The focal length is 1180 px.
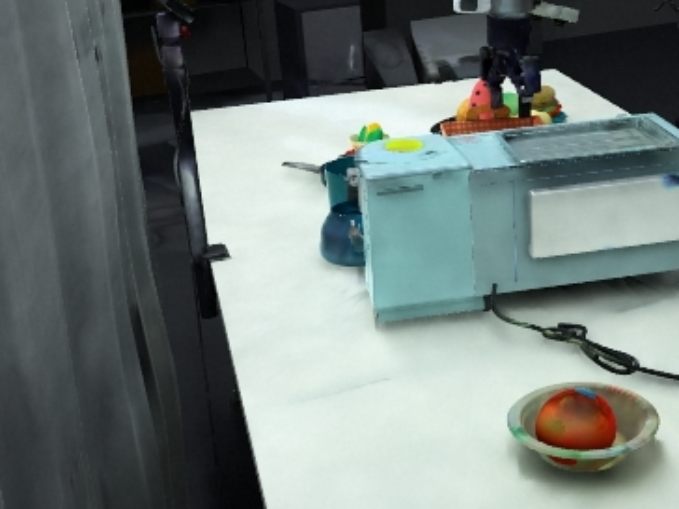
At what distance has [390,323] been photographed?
1.58 m

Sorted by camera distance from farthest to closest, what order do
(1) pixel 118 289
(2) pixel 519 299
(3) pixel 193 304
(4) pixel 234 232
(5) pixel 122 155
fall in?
1. (3) pixel 193 304
2. (4) pixel 234 232
3. (5) pixel 122 155
4. (1) pixel 118 289
5. (2) pixel 519 299

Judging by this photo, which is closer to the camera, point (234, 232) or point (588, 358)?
point (588, 358)

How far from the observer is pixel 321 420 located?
53.34 inches

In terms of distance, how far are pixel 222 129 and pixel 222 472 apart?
2.626 feet

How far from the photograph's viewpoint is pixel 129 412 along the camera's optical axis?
174.0 centimetres

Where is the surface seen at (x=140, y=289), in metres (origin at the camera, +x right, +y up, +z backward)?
(-0.318, -0.057, -1.930)

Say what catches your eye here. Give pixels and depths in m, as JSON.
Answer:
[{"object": "light blue toaster oven", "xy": [422, 228], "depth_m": 1.516}, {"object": "metal tray", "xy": [631, 135], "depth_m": 1.617}]

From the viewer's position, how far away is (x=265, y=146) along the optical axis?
2.42 metres

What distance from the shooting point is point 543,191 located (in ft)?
4.95

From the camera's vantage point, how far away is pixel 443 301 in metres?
1.57

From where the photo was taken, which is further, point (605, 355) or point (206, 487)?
point (206, 487)

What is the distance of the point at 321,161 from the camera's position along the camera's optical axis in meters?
2.29

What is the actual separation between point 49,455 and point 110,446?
269mm

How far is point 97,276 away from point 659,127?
2.606 feet

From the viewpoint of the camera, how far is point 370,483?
1223 millimetres

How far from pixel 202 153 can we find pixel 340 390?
1.09m

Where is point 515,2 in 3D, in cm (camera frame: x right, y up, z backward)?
(27.9, 40.0, -184.8)
